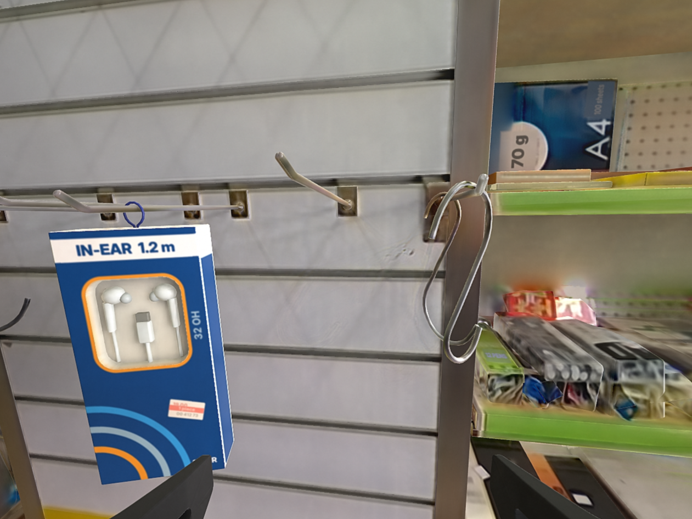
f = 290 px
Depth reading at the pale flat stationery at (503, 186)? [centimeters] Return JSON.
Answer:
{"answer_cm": 33.7}
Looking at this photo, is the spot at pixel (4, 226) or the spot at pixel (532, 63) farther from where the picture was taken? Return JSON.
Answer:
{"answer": "spot at pixel (532, 63)"}
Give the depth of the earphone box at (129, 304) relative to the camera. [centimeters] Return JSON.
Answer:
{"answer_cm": 19.8}
